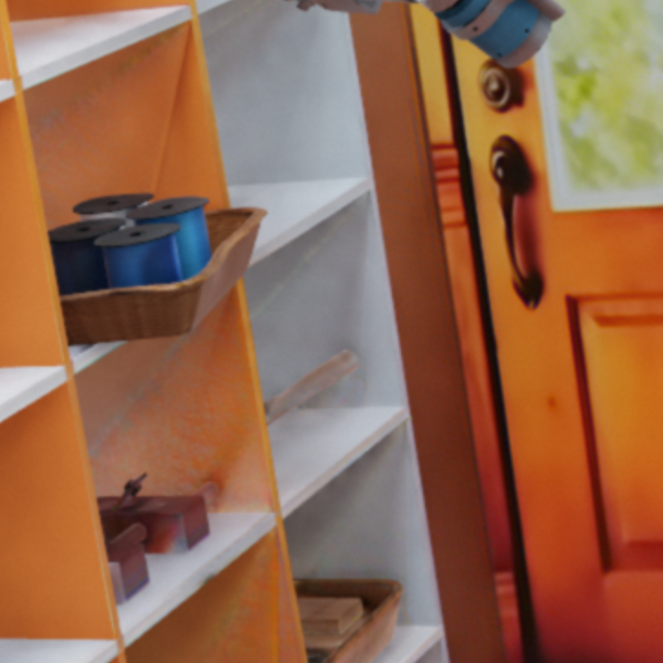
For this image, determine the depth of point (301, 440). I need it in cm. A rough figure will do. Return JSON.
Answer: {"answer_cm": 370}
What depth would a depth sensor at the camera report for point (354, 623), in cm? A rough figure will do. Return JSON.
Answer: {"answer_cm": 380}
Give me the range from the camera to point (350, 425). I need it in cm. A rough figure will do. Return JSON.
Answer: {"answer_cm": 373}
What's the depth to point (594, 359), in cm? A rough figure will do. Return JSON.
Answer: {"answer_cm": 414}
From this vantage point, how far off is point (504, 264), in cm? A rough figure will do. Return JSON.
Answer: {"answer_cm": 415}
For this image, determine the depth of point (436, 65). I need it in cm. A rough figure will do. Return JSON.
Answer: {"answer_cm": 410}
